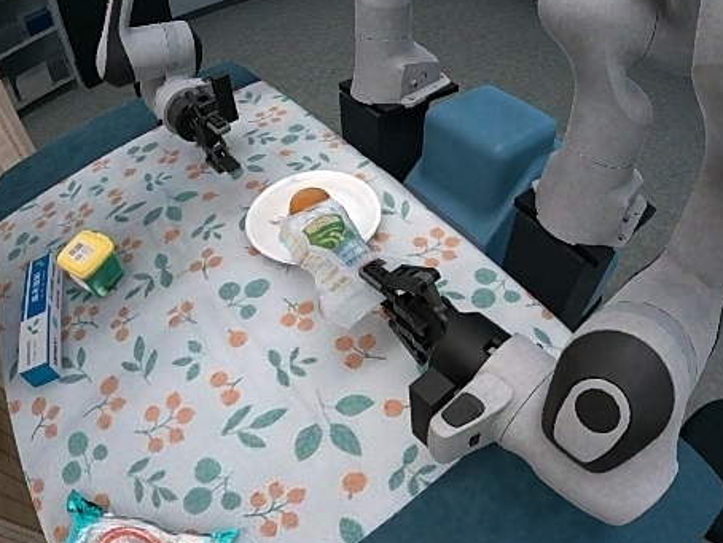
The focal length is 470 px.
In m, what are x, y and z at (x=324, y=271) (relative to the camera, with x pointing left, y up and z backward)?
(0.040, 0.000, -0.497)

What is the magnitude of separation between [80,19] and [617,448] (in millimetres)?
1833

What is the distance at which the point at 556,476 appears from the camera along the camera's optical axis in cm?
30.6

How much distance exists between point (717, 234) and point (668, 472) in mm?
175

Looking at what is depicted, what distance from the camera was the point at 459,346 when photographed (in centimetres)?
37.7

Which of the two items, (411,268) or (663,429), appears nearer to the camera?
(663,429)

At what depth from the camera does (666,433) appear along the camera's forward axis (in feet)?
0.786

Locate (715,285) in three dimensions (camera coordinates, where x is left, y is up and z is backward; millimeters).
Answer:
(-263, -7, -276)

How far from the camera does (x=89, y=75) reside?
1.420 m

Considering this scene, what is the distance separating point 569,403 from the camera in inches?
10.50

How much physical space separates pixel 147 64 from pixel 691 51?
0.768 metres

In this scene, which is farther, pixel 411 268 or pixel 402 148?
pixel 402 148

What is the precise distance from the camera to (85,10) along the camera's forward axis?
4.119ft

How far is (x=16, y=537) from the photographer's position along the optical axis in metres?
0.780

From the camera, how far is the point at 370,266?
1.552 ft

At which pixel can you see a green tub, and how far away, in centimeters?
(94, 282), 60.1 centimeters

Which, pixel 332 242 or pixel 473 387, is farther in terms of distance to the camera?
pixel 332 242

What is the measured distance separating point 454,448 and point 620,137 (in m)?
0.431
